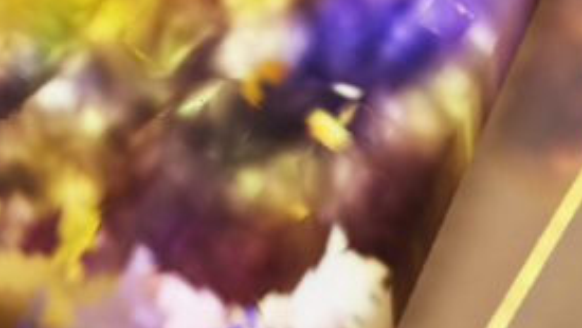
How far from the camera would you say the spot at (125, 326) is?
Approximately 86.3 cm.
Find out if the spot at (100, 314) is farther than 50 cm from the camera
Yes.
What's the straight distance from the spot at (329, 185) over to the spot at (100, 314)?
Roughly 4.3 cm.
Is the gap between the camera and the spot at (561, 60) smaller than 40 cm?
No.
